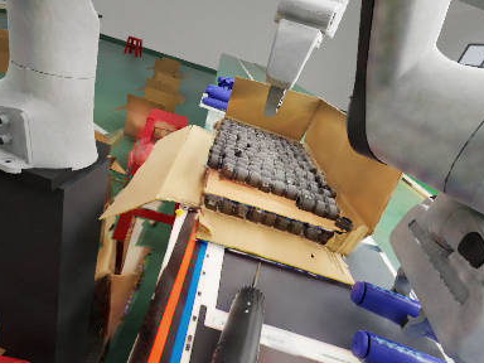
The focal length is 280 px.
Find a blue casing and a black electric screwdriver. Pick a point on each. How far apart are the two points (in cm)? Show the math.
Blue casing: at (387, 303), depth ≈ 33.4 cm
Black electric screwdriver: at (236, 330), depth ≈ 25.2 cm
Offset across the image ≈ 18.7 cm
Depth offset = 33.4 − 25.2 = 8.2 cm
Distance = √(offset across the image² + depth offset²) = √(18.7² + 8.2²) = 20.4 cm
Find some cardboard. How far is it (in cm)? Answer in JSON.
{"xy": [294, 212], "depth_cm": 47.5}
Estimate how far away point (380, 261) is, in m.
0.495
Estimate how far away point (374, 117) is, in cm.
24.0
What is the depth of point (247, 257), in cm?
40.1
